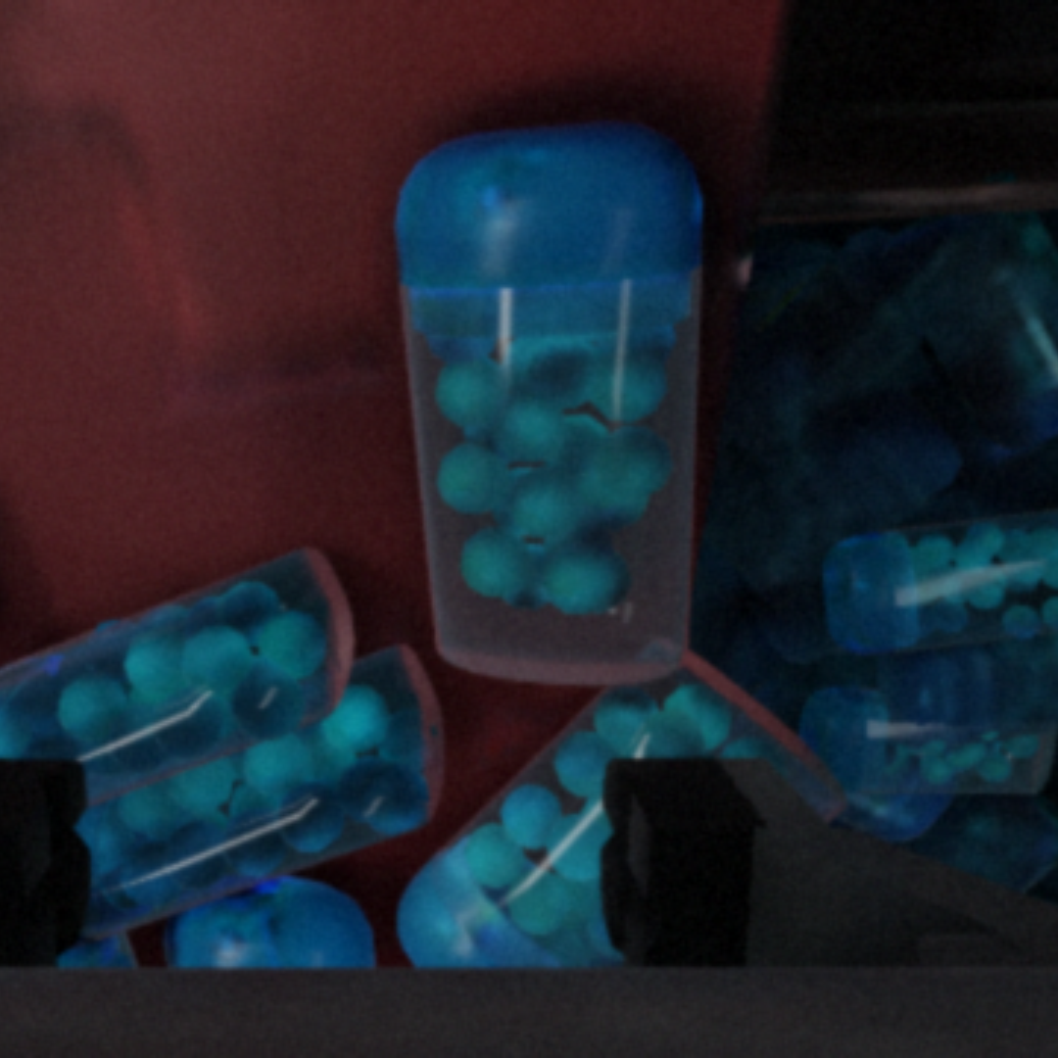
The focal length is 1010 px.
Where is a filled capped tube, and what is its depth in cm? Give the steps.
Pixel: (530, 533)
Endpoints: (420, 491), (693, 472)
Span in the image = √((693 − 420)² + (491 − 472)²) = 274 px
Real span ≈ 3.5 cm
Distance from the camera = focal length × real span / span in the image = 1010 × 3.5 / 274 = 12.9 cm
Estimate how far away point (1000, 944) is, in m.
0.062
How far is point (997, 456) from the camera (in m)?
0.314
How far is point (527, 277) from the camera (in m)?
0.115
